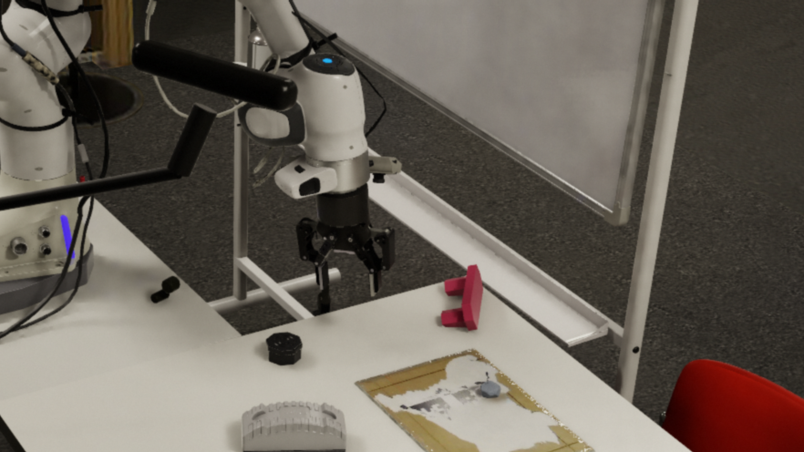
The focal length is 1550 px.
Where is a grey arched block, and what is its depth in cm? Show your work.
Position in the image: (290, 420)
Endpoints: (241, 428), (345, 426)
Apparent size = sqrt((345 - 241)^2 + (428 - 426)^2) = 104 px
Real size ≈ 13.8 cm
Distance from the camera = focal length * real size / apparent size = 1550 * 13.8 / 104 = 205.7 cm
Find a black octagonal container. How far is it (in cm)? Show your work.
Position in the image: (289, 345)
Endpoints: (266, 348), (301, 348)
Apparent size = 301 - 266 = 35 px
Real size ≈ 5.1 cm
Distance from the camera = focal length * real size / apparent size = 1550 * 5.1 / 35 = 225.9 cm
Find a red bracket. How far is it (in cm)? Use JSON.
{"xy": [450, 318], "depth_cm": 238.2}
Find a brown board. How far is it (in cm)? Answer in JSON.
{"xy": [494, 443], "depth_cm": 213.3}
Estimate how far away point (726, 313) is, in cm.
398.9
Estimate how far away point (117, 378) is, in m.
2.206
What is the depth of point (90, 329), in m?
2.312
